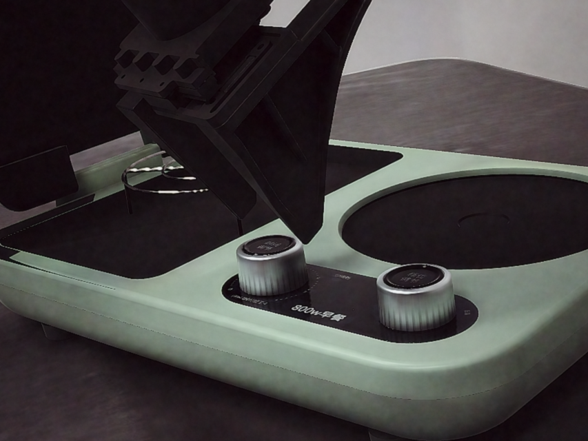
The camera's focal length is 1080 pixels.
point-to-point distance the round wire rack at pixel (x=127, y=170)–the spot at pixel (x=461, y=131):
0.378 m.
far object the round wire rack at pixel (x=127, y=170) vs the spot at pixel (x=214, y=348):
The round wire rack at pixel (x=127, y=170).
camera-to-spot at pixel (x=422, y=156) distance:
0.696 m.
